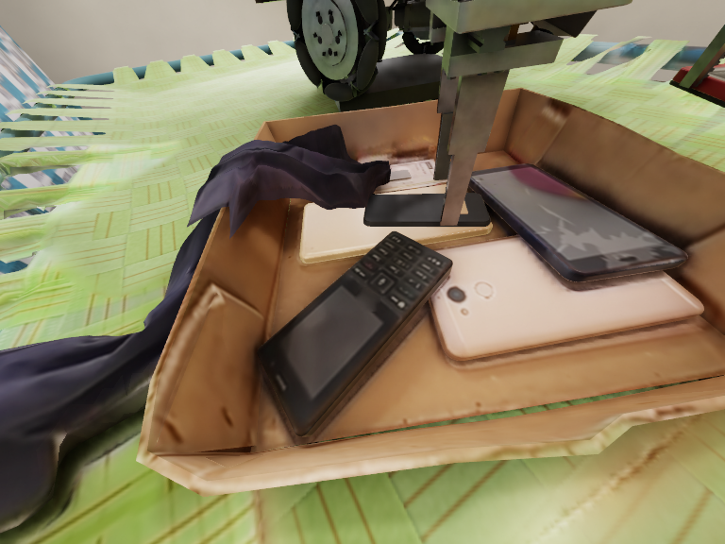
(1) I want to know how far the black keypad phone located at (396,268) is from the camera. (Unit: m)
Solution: 0.15m
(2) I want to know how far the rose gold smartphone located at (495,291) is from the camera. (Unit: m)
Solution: 0.15m
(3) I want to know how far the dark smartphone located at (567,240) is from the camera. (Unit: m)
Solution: 0.15m
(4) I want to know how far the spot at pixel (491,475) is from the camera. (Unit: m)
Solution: 0.10m
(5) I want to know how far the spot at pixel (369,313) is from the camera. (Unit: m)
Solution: 0.14m
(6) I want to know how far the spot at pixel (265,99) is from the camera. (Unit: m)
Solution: 0.55m
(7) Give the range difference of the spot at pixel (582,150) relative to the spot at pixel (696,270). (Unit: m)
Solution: 0.06m
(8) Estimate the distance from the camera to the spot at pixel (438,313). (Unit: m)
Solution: 0.14m
